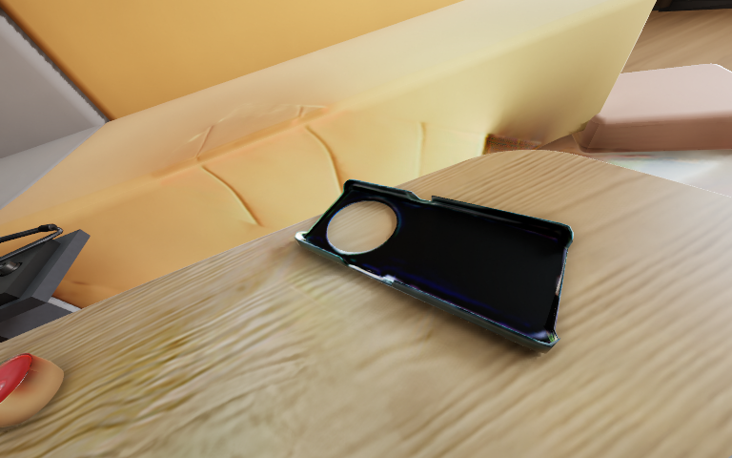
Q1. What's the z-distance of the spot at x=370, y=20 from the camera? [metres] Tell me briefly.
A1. Somewhere near 0.901 m.

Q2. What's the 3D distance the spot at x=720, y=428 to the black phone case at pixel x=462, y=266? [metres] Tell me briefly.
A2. Just about 0.101 m.

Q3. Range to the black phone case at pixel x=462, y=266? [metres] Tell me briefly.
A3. The camera is 0.145 m from the black phone case at pixel x=462, y=266.

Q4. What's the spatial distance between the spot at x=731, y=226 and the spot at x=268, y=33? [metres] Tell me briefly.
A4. It comes to 1.088 m.

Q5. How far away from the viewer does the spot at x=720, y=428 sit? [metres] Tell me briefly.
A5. Maybe 0.084 m.

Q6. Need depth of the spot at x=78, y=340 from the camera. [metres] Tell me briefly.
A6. Around 0.171 m.

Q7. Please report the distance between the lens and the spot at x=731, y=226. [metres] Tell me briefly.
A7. Looks like 0.130 m.

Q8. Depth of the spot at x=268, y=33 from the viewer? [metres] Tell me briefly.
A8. About 0.815 m from the camera.

